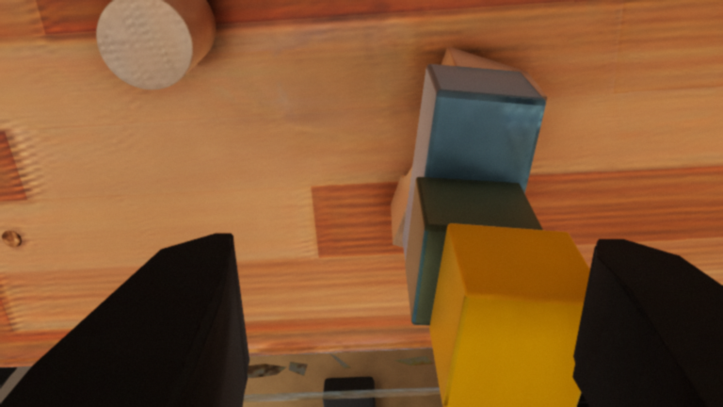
### Is the blue block located at (478, 112) at a distance of less than 7 inches from the tips of the gripper fingers? (yes/no)
Yes.

### Between pixel (441, 53) and pixel (438, 172), which lies closer to the gripper fingers?
Pixel (438, 172).

### How far to go forward till I'm level with pixel (465, 138), in inches? Round it.
3 inches.

### Must the jaws be moved left so they line up with pixel (465, 138)? (yes/no)
No.

